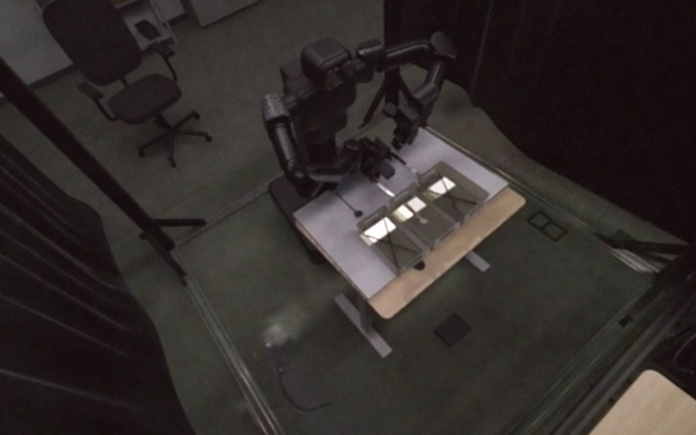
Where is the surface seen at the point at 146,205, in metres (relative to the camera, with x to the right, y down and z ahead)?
(-1.465, -0.082, 2.522)

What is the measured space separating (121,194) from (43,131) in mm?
469

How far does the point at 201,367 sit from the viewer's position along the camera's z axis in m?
1.833

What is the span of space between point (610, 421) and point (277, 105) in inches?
53.34

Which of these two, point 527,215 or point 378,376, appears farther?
point 527,215

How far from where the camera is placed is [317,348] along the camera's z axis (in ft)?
6.119

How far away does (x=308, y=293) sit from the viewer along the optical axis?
80.74 inches

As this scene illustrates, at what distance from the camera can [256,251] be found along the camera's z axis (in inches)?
88.12

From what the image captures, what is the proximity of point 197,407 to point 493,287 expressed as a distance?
1.660 meters

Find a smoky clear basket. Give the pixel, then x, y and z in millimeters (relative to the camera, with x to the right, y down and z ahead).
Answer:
(457, 185), at (470, -138, 1634)

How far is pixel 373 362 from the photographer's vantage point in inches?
71.35

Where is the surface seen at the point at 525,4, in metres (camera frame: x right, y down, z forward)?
(0.995, -1.207, 2.174)

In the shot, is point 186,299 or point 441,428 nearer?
point 441,428

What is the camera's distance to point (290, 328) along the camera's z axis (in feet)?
6.351

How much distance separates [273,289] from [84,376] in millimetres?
1005

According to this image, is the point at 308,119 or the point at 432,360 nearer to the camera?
the point at 308,119

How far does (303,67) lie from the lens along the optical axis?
127.2 centimetres

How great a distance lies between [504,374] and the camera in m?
1.758
